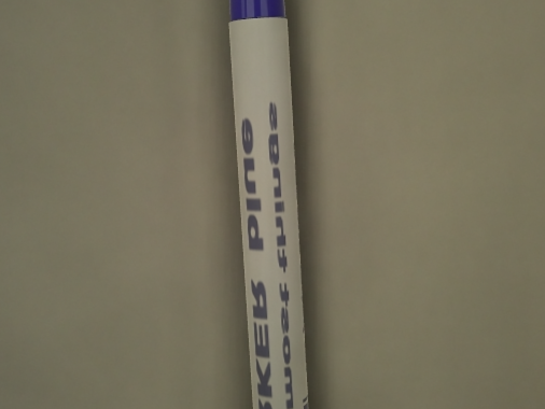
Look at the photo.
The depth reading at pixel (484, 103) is 11.2 centimeters.
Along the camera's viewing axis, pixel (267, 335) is 10.7 centimeters out.
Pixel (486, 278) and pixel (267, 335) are 3.5 centimeters apart.
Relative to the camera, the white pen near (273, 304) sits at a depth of 10.6 centimeters.
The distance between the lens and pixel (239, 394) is 11.8 centimeters.
